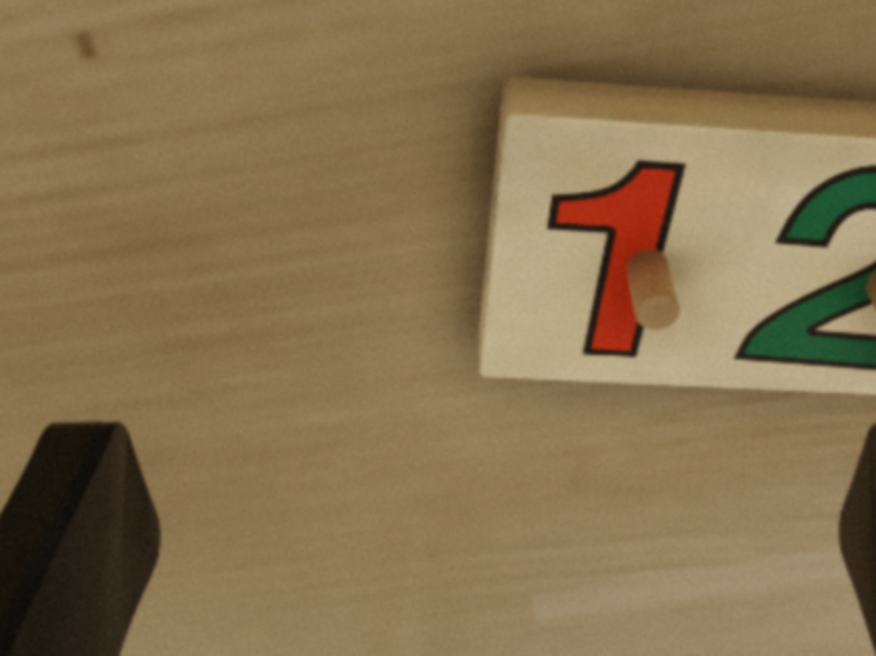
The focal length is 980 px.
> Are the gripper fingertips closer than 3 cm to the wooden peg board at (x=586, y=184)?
No.
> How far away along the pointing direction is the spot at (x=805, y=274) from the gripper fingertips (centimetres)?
Roughly 4.6 cm.
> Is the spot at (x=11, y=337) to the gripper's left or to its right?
For the spot at (x=11, y=337), it's left.
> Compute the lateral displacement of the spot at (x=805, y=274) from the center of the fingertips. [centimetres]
Estimate: 5.0 cm right.
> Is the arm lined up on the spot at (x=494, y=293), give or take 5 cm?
Yes.
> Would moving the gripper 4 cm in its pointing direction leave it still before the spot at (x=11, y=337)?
Yes.
